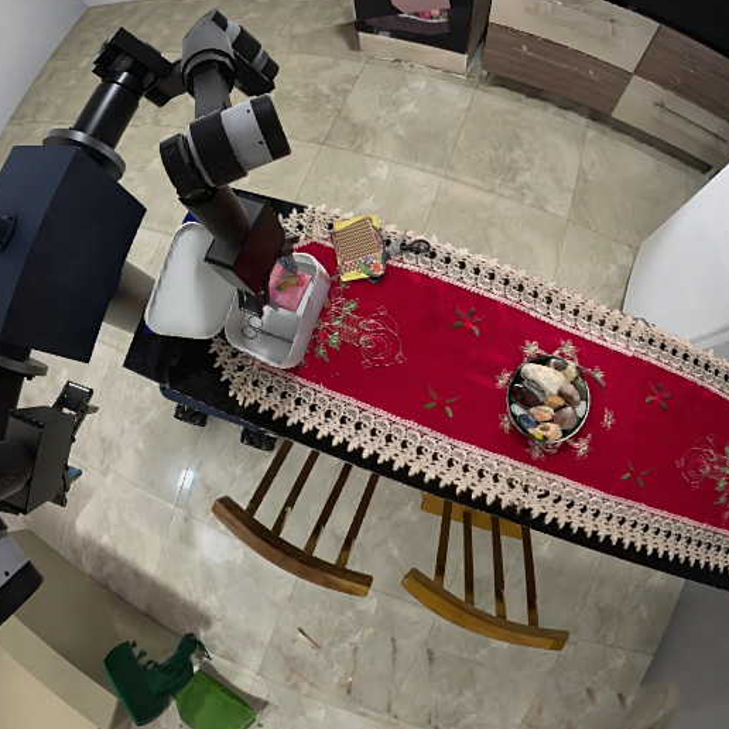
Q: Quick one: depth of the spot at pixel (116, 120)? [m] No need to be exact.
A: 0.65 m
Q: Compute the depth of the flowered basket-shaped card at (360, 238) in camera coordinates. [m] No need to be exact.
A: 0.80 m
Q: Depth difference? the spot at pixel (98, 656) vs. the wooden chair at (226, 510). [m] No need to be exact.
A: 0.41 m
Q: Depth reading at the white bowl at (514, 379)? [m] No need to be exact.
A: 0.74 m
